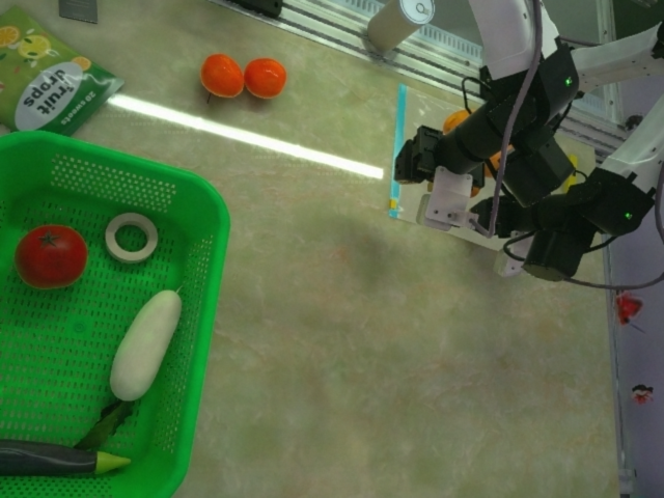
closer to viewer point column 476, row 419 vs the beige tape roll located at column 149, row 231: The beige tape roll located at column 149, row 231.
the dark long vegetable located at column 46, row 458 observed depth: 550 mm.
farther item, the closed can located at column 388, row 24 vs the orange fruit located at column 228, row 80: The closed can.
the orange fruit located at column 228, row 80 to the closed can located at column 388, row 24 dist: 306 mm.
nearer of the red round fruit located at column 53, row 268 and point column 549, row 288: The red round fruit located at column 53, row 268.
